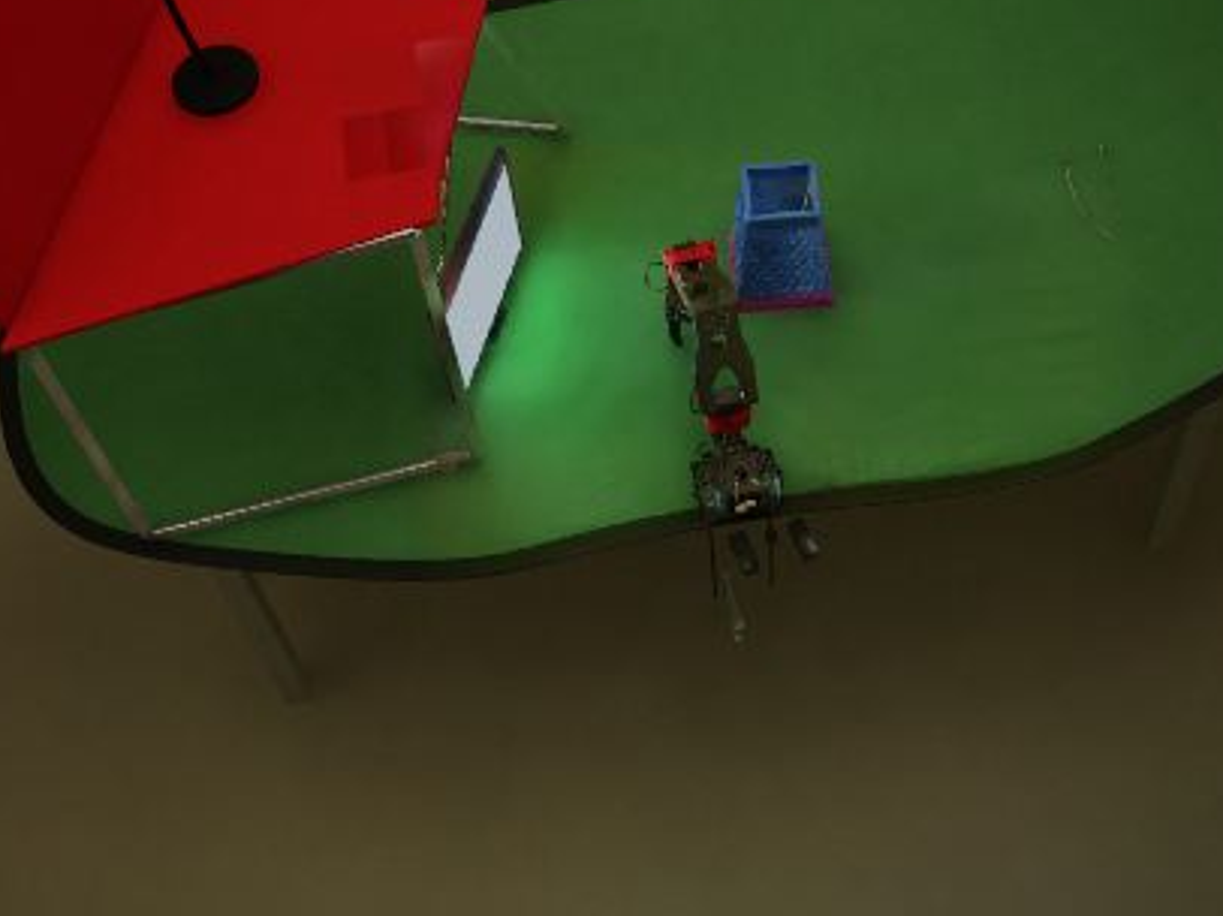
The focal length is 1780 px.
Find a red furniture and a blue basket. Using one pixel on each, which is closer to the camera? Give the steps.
Red furniture: at (100, 109), depth ≈ 198.3 cm
Blue basket: at (790, 242), depth ≈ 220.6 cm
Depths: 198.3 < 220.6
Closer to the camera: red furniture
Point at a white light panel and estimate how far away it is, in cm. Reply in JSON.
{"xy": [483, 266], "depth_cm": 223.8}
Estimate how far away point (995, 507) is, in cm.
291.9
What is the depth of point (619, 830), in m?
2.69
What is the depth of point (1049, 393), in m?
2.17
